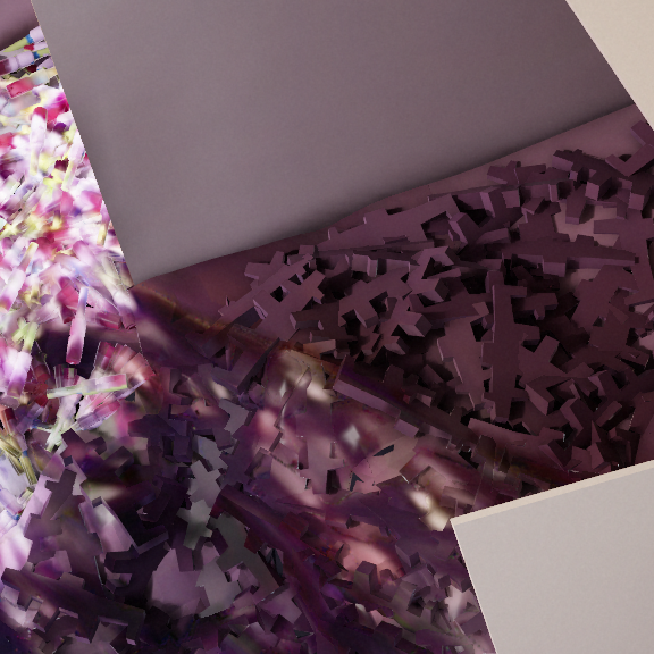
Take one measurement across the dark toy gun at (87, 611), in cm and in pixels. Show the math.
Physical size ≈ 8.9 cm
Opposite edges: (19, 592), (141, 626)
Apparent size = √((141 - 19)² + (626 - 592)²) = 127 px
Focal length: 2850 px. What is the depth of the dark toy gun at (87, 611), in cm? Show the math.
Distance from the camera = focal length · physical size / apparent size = 2850 · 8.9 / 127 = 199.7 cm
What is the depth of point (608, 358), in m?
1.936
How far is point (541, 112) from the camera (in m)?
2.008
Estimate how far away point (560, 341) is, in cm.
194.5
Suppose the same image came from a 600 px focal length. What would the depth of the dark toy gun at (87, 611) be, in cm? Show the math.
Distance from the camera = focal length · physical size / apparent size = 600 · 8.9 / 127 = 42.0 cm
